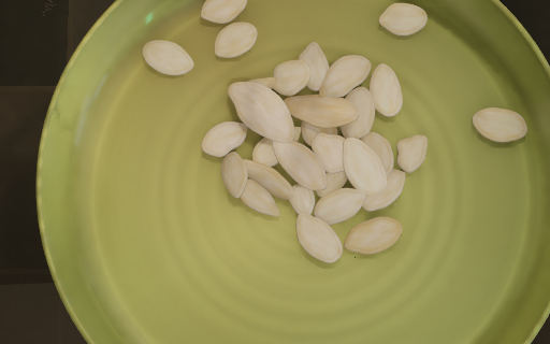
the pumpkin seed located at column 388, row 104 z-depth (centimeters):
60.6
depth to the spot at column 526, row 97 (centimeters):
60.4
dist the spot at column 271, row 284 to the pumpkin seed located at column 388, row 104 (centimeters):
7.6
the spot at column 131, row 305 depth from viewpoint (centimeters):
59.3
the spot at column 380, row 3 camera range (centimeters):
61.9
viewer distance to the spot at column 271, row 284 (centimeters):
59.3
